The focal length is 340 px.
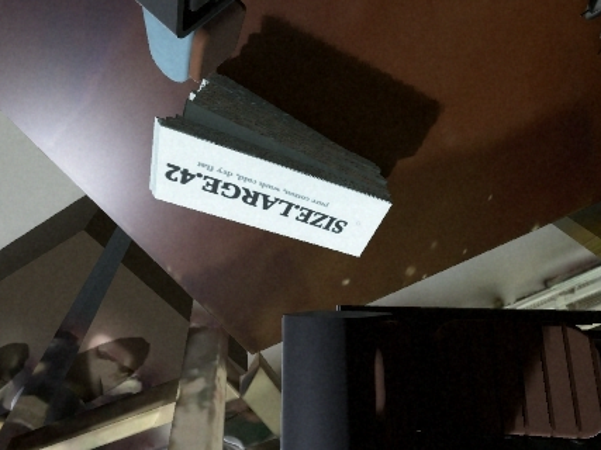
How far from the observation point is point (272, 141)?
0.562 ft

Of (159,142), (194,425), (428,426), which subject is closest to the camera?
(428,426)

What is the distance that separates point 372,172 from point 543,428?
173mm

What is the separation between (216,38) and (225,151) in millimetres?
74

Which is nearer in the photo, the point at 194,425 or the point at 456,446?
the point at 456,446

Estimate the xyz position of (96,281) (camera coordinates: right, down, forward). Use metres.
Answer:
(-0.379, 0.104, 0.601)

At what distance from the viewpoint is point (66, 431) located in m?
0.360

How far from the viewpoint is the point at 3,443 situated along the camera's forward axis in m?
0.376

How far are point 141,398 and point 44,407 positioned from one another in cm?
18.6

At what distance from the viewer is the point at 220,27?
82 millimetres

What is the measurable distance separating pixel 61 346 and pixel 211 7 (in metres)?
0.578

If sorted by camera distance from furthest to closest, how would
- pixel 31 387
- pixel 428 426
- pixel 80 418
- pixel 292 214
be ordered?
pixel 31 387, pixel 80 418, pixel 292 214, pixel 428 426

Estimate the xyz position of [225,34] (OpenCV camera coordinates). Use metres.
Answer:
(-0.020, -0.050, 0.087)

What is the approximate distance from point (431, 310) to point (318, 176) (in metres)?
0.119

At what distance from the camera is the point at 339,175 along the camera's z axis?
18.9cm

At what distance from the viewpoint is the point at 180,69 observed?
0.091 metres

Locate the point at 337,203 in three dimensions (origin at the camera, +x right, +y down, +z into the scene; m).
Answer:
(0.019, -0.012, 0.181)

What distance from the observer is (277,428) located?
412 millimetres

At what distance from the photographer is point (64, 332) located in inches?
20.06

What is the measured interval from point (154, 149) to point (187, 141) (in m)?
0.017

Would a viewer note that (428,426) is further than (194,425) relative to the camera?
No

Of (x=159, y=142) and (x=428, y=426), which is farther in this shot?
(x=159, y=142)

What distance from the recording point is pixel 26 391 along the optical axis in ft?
1.420
